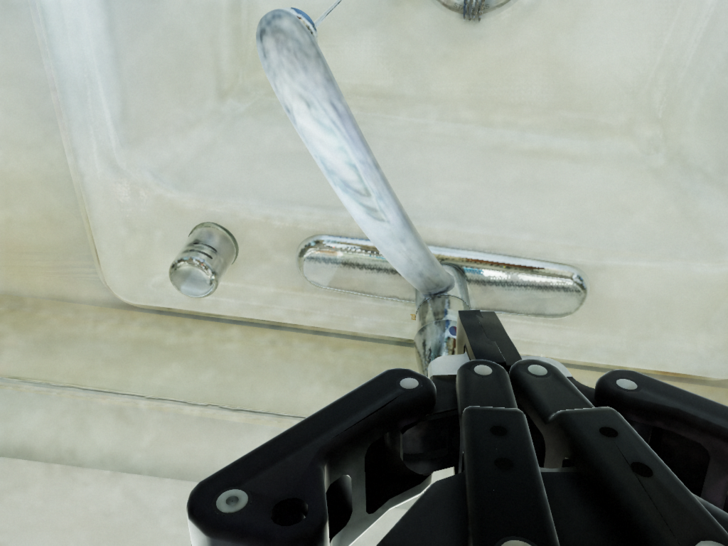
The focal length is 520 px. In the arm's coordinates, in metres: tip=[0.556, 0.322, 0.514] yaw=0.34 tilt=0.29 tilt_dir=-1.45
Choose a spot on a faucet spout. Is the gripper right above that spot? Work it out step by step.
Faucet spout: at (390, 227)
Where the gripper would land: (434, 48)
Gap right in the image ~ -0.031 m
Gap up in the image ~ -0.034 m
Image right, in the arm's axes = (cos(yaw), sin(yaw)) = (cos(0.34), sin(0.34)) = (0.943, 0.333)
Image up, in the arm's axes = (-sin(yaw), cos(yaw)) = (-0.333, 0.943)
Move = gap right * image right + gap up * image up = -0.031 * (0.943, 0.333) + (-0.034) * (-0.333, 0.943) = (-0.018, -0.042) m
Goal = tip + move = (0.556, 0.322) + (-0.018, -0.042) = (0.538, 0.280) m
Length of the move = sqrt((-0.018)**2 + (-0.042)**2) = 0.046 m
Lined up (within 0.02 m)? 0.046 >= 0.02, so no
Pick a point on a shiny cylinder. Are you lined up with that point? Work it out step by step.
Shiny cylinder: at (207, 253)
Where the gripper would land: (434, 48)
Gap right in the image ~ -0.181 m
Gap up in the image ~ -0.108 m
Image right, in the arm's axes = (cos(yaw), sin(yaw)) = (cos(0.34), sin(0.34)) = (0.943, 0.333)
Image up, in the arm's axes = (-sin(yaw), cos(yaw)) = (-0.333, 0.943)
Move = gap right * image right + gap up * image up = -0.181 * (0.943, 0.333) + (-0.108) * (-0.333, 0.943) = (-0.135, -0.162) m
Goal = tip + move = (0.556, 0.322) + (-0.135, -0.162) = (0.421, 0.160) m
Length of the move = sqrt((-0.135)**2 + (-0.162)**2) = 0.211 m
Lined up (within 0.02 m)? 0.211 >= 0.02, so no
